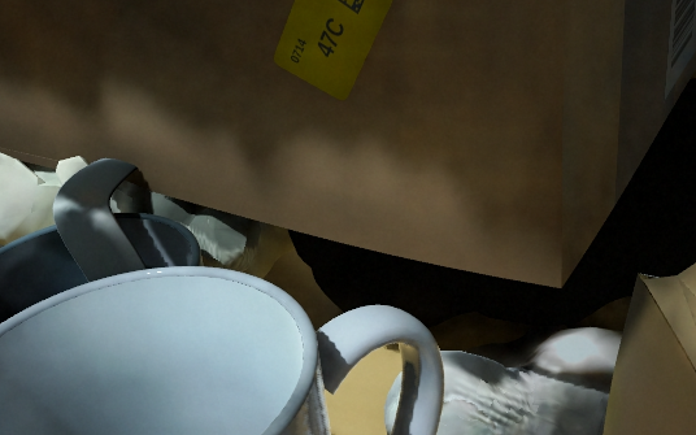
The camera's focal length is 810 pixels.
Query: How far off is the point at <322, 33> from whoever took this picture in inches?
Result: 9.5 inches
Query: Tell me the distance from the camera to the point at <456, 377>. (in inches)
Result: 11.4 inches
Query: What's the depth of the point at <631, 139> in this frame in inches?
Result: 10.9 inches
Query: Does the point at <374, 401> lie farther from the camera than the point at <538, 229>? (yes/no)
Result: yes
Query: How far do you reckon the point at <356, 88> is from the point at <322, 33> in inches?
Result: 0.8 inches
